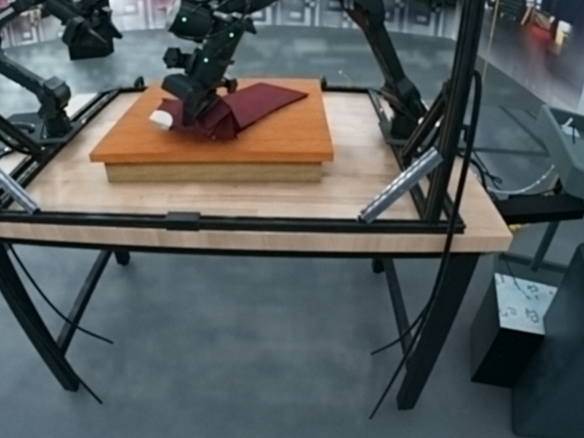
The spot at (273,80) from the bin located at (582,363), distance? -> 1.123 meters
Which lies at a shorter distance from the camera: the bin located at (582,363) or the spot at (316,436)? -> The bin located at (582,363)
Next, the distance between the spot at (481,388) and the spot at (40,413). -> 1.487 meters
